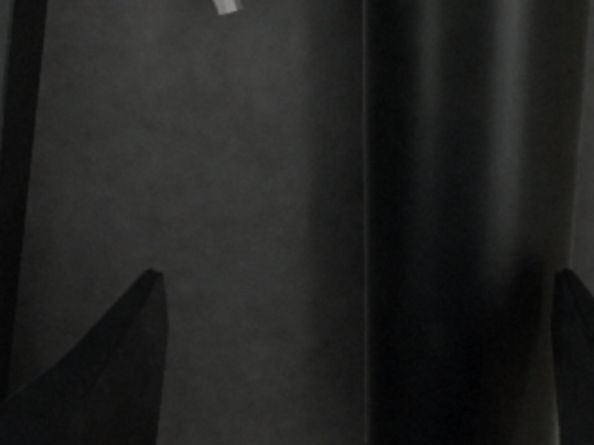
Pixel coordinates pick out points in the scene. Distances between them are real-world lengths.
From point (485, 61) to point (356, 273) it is 2.9 inches.
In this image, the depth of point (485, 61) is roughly 5.4 inches.
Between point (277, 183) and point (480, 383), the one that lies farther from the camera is point (277, 183).
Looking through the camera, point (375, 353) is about 6.8 inches away.
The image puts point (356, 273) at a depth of 7.9 inches.
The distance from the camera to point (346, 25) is 7.0 inches.
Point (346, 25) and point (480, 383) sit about 2.9 inches from each other.
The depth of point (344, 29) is 7.0 inches.
